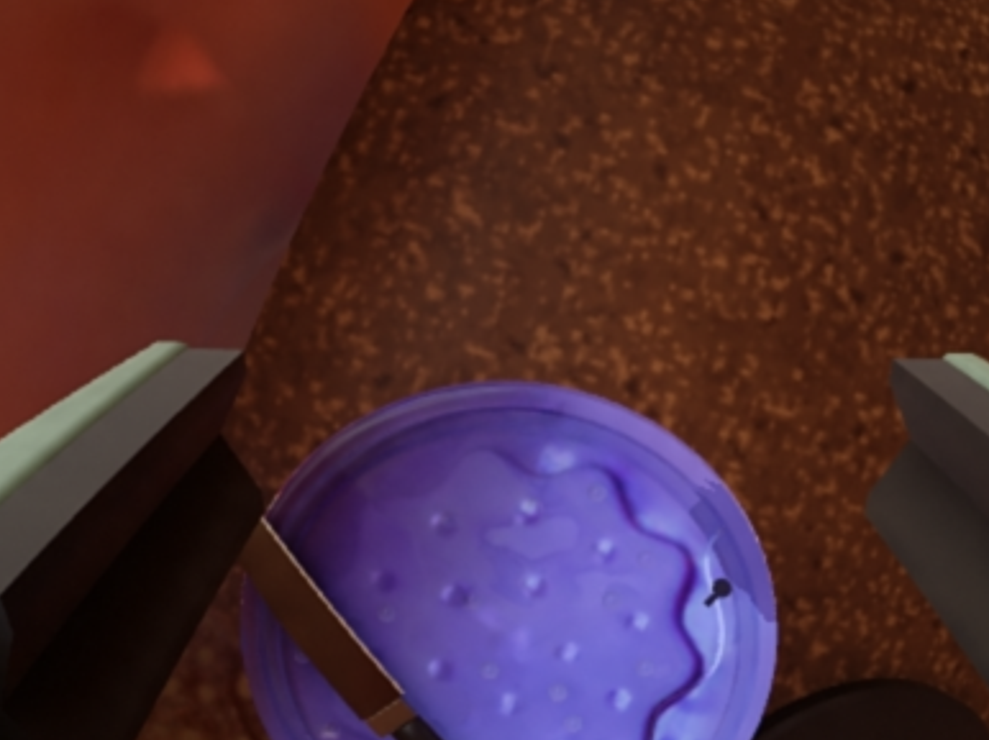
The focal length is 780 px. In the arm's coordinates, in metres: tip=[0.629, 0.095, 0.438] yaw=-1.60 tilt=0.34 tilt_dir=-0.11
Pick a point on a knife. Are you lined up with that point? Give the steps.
Knife: at (352, 679)
Where the gripper would land: (518, 371)
Gap right in the image: about -0.070 m
Gap up in the image: about -0.125 m
Image right, in the arm's axes = (cos(yaw), sin(yaw)) = (cos(-1.60), sin(-1.60)) = (-0.029, -1.000)
Image up, in the arm's axes = (-sin(yaw), cos(yaw)) = (1.000, -0.029)
Move = gap right * image right + gap up * image up = -0.070 * (-0.029, -1.000) + (-0.125) * (1.000, -0.029) = (-0.123, 0.074) m
New position = tip + move = (0.629, 0.095) + (-0.123, 0.074) = (0.506, 0.169) m
Distance to move = sqrt((-0.123)^2 + 0.074^2) = 0.144 m
Lined up (within 0.02 m)? 0.144 >= 0.02, so no
